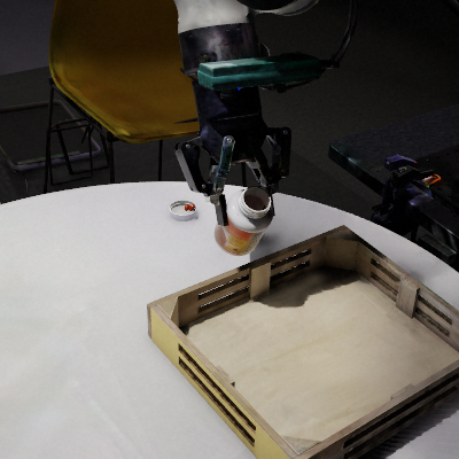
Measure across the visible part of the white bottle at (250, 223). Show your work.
Real size ≈ 4.9 cm
Edge pixels: (227, 212), (264, 231)
Apparent size = √((264 - 227)² + (231 - 212)²) = 42 px
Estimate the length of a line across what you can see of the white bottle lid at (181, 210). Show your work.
Real size ≈ 4.0 cm
Edge pixels: (168, 210), (197, 210)
Apparent size = 197 - 168 = 29 px
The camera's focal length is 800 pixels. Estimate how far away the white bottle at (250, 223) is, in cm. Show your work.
Depth = focal length · real size / apparent size = 800 · 4.9 / 42 = 93.3 cm
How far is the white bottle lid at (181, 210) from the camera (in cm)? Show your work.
Depth = focal length · real size / apparent size = 800 · 4.0 / 29 = 110.3 cm
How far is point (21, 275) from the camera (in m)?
1.011
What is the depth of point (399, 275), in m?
1.017
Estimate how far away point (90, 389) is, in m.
0.870
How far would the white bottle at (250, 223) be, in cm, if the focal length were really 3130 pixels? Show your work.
Depth = focal length · real size / apparent size = 3130 · 4.9 / 42 = 365.2 cm
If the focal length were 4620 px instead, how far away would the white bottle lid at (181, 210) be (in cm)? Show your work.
Depth = focal length · real size / apparent size = 4620 · 4.0 / 29 = 637.2 cm
